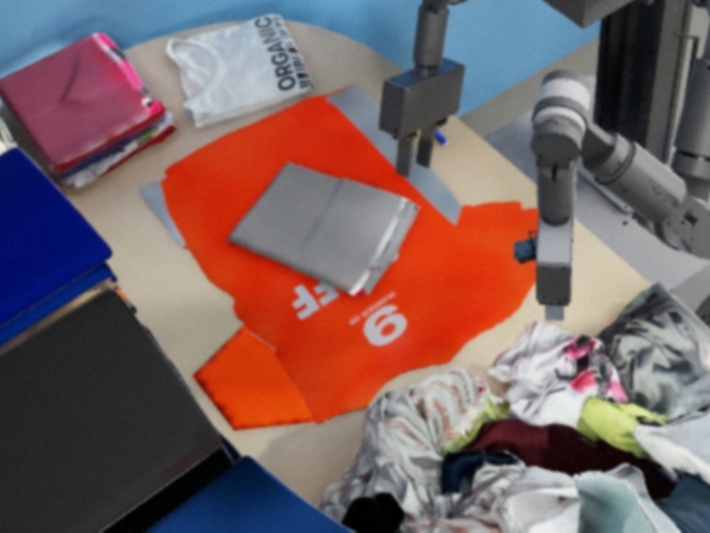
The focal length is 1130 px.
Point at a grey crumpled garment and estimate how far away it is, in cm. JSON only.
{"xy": [643, 337], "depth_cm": 153.6}
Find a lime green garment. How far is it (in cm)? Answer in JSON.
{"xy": [589, 423], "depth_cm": 149.3}
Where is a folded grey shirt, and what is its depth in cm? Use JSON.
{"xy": [361, 230], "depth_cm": 178.0}
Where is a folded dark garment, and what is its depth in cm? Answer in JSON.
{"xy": [114, 434], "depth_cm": 106.1}
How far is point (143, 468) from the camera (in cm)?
103.6
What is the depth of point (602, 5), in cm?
169.4
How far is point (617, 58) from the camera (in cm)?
218.0
